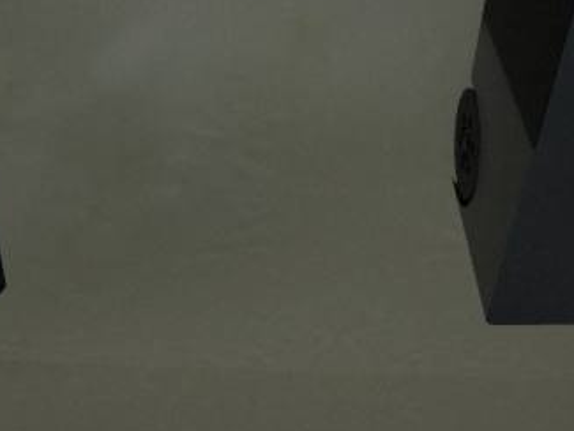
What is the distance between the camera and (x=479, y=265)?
2.747 feet

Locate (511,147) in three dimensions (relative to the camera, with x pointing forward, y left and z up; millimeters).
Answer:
(709, -217, 66)

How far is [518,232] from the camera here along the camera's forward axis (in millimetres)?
715

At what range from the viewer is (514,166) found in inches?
27.46

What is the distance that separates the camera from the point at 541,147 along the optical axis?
0.64m

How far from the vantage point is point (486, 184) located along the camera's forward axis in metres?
0.80

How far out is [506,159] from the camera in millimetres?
727

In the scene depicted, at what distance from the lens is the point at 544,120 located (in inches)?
24.46

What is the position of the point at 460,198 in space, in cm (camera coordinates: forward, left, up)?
(96.4, -22.8, 2.2)

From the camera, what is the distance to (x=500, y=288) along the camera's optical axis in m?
0.78

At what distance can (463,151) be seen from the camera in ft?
3.05
